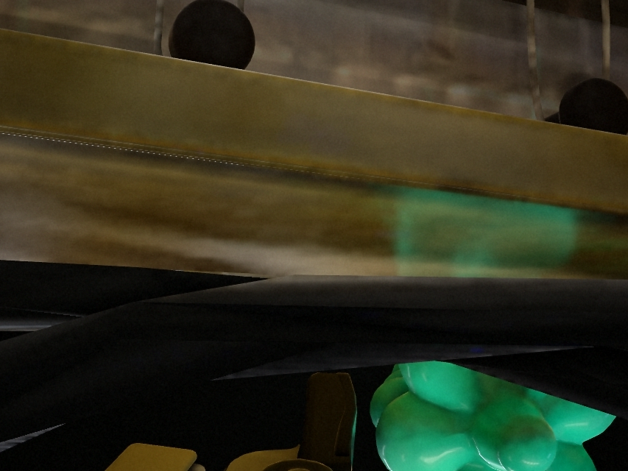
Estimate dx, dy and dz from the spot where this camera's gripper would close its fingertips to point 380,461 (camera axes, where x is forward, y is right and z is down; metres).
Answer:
(0.057, -0.018, 0.024)

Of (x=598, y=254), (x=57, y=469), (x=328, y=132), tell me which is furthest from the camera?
(x=57, y=469)

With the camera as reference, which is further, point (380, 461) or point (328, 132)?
point (380, 461)

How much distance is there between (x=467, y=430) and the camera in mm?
141

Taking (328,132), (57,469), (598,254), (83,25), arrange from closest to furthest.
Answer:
1. (328,132)
2. (598,254)
3. (57,469)
4. (83,25)

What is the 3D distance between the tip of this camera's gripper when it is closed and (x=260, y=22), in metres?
0.122

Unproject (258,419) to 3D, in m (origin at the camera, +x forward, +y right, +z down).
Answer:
(0.215, -0.014, 0.045)

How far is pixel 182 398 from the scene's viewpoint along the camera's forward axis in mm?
209

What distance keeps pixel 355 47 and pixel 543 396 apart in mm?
130

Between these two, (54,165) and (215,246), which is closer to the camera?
(54,165)

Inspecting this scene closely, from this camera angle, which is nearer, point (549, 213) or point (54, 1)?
point (549, 213)

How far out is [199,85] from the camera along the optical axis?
82 mm

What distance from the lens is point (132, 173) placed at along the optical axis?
0.287 feet

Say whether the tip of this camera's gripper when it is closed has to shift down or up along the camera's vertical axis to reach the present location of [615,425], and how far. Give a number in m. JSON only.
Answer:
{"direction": "down", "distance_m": 0.021}

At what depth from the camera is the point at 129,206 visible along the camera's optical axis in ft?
0.338

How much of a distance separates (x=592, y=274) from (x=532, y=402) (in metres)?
0.023

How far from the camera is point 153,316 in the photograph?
36mm

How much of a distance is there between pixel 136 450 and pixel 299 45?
5.72 inches

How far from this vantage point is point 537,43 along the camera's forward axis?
0.265 meters

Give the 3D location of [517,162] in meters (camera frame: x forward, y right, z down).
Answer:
(0.093, 0.021, -0.008)

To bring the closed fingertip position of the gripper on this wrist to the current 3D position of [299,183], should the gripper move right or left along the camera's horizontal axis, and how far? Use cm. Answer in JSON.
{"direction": "left", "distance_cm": 3.6}

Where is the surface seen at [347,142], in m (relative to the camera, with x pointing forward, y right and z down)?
(0.086, 0.003, -0.009)

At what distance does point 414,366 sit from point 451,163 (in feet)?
0.202

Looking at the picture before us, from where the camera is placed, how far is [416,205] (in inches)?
3.82

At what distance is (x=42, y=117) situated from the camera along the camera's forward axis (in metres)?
0.076

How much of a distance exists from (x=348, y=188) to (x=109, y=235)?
0.045 metres

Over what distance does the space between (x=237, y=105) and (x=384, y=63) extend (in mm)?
169
